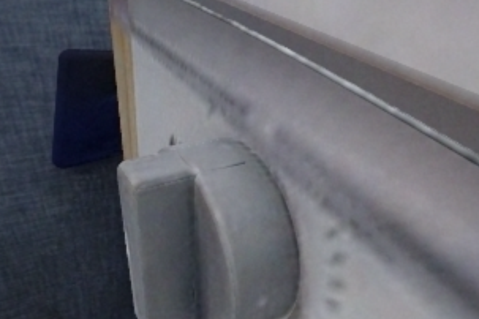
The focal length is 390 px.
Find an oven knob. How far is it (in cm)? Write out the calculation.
Pixel: (211, 270)
Opposite edges: (128, 255), (295, 233)
Span in pixels = sqrt((295 - 128)^2 + (255 - 233)^2) = 168 px
True span ≈ 3.0 cm
Distance from the camera = focal length * true span / span in pixels = 390 * 3.0 / 168 = 7.0 cm
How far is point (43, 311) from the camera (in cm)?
29.8
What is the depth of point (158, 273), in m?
0.07
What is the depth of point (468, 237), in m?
0.04
